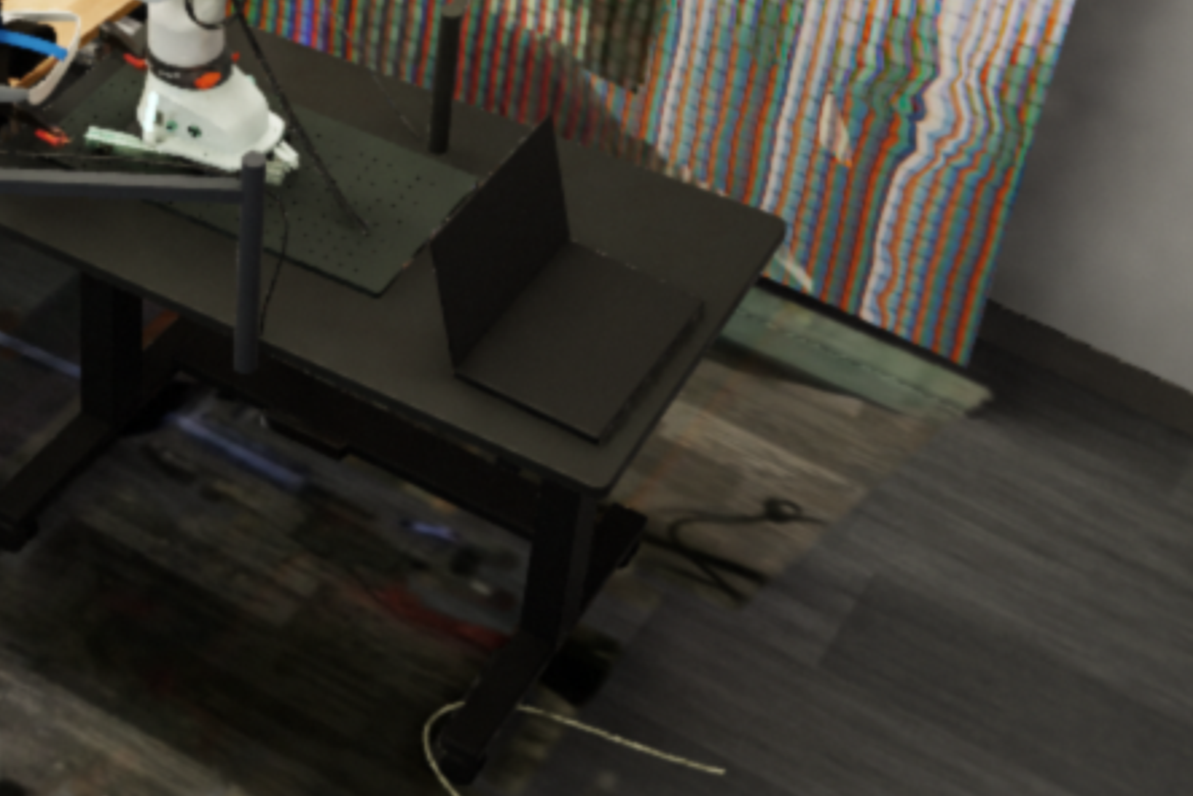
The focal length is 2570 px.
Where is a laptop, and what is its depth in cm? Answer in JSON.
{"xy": [495, 256], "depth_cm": 373.1}
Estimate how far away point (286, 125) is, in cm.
399.9
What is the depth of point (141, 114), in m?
3.94
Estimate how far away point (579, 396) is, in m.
3.68
